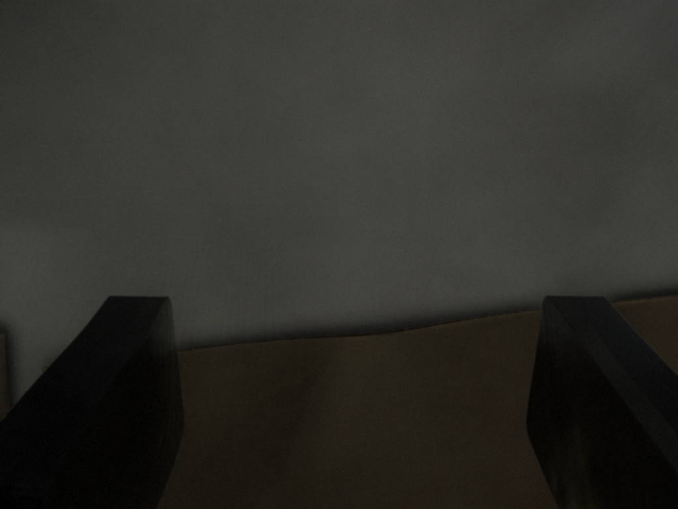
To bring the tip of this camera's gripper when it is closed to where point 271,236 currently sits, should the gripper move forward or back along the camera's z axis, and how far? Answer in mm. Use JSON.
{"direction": "forward", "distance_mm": 58}

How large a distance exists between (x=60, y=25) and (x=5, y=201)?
42 millimetres

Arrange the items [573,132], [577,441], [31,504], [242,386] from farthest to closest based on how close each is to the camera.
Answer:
1. [242,386]
2. [573,132]
3. [577,441]
4. [31,504]

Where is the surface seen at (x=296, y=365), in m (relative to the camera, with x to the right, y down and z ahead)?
(-0.010, 0.027, 0.151)

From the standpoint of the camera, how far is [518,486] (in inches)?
6.46

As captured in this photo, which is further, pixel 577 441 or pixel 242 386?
pixel 242 386

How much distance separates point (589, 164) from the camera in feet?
0.448

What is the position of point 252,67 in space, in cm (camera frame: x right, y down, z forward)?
(-1.8, -3.9, 13.0)

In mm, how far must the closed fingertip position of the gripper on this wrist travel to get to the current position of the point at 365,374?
67

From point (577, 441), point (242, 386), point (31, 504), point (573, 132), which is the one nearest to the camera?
point (31, 504)

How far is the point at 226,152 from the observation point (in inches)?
5.38

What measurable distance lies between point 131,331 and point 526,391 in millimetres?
113

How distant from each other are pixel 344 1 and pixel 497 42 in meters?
0.033

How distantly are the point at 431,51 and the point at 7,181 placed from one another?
0.322 ft

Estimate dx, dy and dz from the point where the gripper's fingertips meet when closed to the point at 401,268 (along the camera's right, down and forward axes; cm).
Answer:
(1.3, -1.0, 6.0)

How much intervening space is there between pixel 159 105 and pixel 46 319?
61 millimetres

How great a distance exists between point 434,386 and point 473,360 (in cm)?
1.2

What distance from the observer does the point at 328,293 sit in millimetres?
148

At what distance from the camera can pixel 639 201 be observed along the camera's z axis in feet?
0.458

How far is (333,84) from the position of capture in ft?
0.430

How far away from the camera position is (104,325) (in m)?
0.070

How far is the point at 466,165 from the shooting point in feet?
0.450

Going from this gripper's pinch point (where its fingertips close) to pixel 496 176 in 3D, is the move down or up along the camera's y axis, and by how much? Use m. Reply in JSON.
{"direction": "up", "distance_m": 0.031}

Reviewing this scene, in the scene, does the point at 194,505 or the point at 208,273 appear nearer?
the point at 208,273

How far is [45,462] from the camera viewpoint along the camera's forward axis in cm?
4.8

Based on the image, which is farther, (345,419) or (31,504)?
(345,419)

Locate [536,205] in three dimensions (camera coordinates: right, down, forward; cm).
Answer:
(4.5, -1.1, 14.0)
